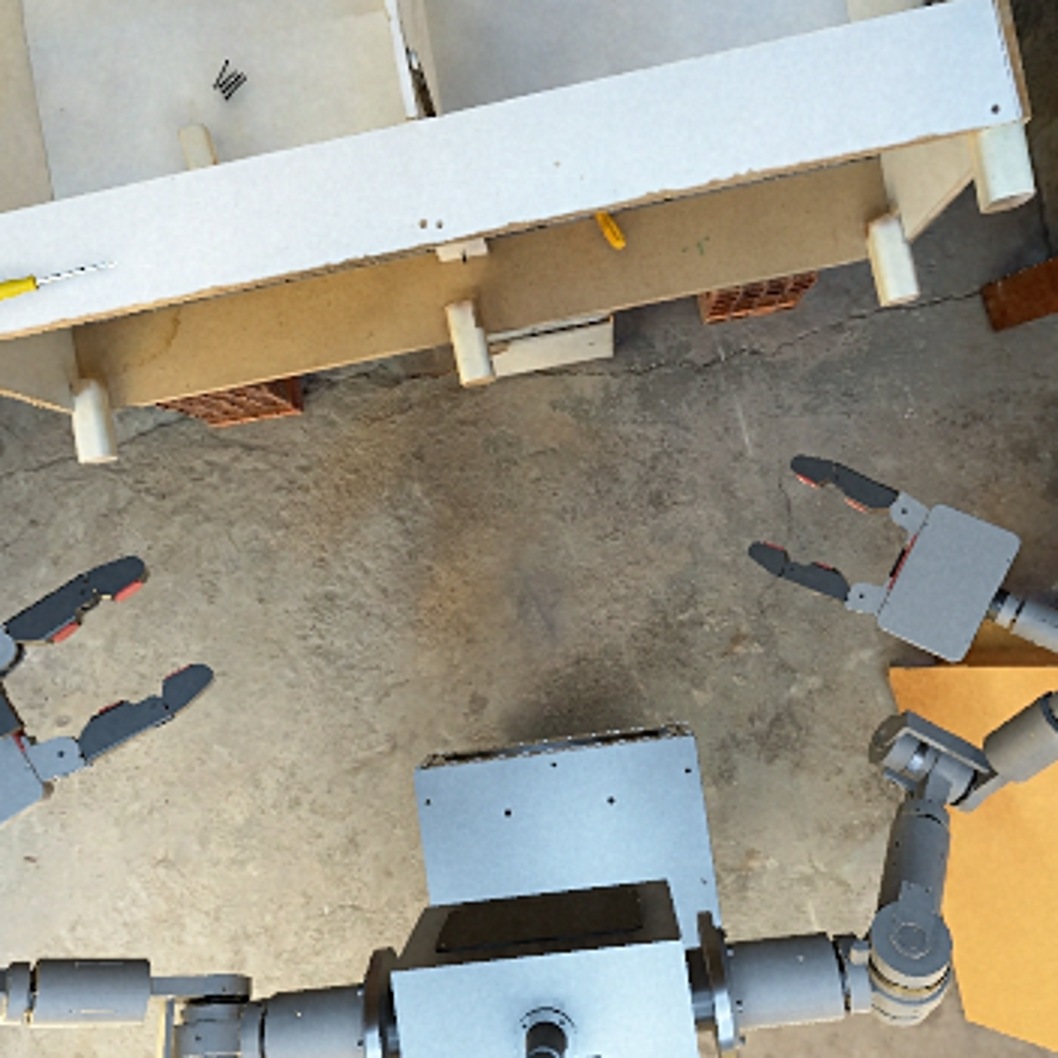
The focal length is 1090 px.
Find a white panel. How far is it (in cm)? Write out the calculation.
Pixel: (915, 67)
Edge pixels: (436, 117), (463, 243)
Size in pixels = √((463 - 436)² + (243 - 117)²) = 129 px
Actual size ≈ 14.3 cm
Distance from the camera = focal length · actual size / size in pixels = 1090 · 14.3 / 129 = 120.8 cm
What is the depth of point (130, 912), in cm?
247.2
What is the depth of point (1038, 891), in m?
2.074
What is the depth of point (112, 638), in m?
2.489
